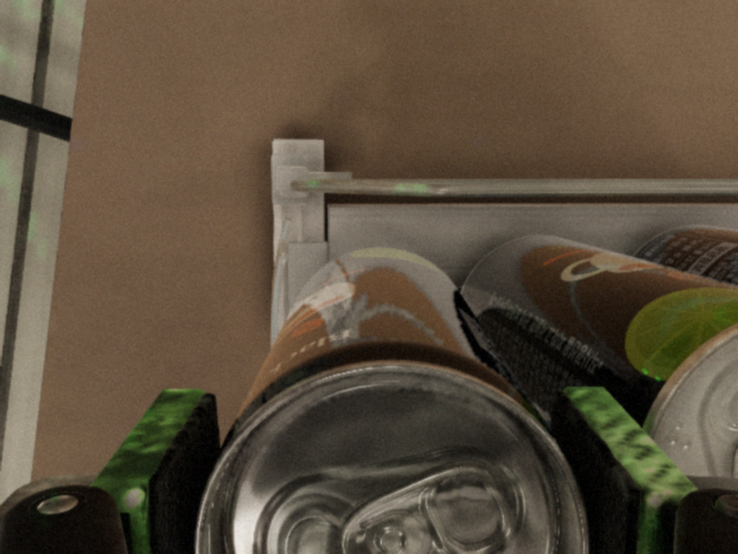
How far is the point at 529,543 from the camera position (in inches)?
3.77

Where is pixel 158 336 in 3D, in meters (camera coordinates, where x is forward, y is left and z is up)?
(0.226, 0.068, -0.019)

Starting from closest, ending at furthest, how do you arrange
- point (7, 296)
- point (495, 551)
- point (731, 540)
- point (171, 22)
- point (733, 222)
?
point (731, 540), point (495, 551), point (171, 22), point (733, 222), point (7, 296)

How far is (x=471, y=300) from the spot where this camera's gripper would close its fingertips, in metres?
0.09

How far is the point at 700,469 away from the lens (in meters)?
0.12

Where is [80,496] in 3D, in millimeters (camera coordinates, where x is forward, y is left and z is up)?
(76, 32, -24)

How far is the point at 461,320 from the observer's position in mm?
125

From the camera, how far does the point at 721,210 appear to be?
0.762 ft

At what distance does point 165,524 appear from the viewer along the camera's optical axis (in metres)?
0.09

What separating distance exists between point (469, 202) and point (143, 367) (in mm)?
120

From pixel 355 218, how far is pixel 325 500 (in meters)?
0.13

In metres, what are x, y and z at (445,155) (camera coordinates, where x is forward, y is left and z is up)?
(0.228, -0.025, 0.040)

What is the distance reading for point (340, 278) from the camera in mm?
156

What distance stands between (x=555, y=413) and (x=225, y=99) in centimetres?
14.9

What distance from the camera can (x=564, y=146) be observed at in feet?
0.76

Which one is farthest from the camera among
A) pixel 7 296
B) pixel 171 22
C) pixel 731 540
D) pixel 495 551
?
pixel 7 296

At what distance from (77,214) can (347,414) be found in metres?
0.16

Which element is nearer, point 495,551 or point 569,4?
point 495,551

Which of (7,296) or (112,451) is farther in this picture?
(7,296)

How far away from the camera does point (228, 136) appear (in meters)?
0.22

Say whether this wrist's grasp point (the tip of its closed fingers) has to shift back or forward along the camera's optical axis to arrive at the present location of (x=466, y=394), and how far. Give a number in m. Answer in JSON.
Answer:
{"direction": "back", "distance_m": 0.031}

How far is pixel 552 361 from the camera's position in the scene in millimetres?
145

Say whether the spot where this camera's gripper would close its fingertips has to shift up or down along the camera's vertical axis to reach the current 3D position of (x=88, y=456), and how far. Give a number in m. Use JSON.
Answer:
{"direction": "down", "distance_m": 0.030}

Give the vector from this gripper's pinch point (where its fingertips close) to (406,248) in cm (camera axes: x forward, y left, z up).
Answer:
(9.7, -0.9, 3.8)

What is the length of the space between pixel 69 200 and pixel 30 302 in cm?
16.3

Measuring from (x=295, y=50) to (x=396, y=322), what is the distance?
0.449 feet
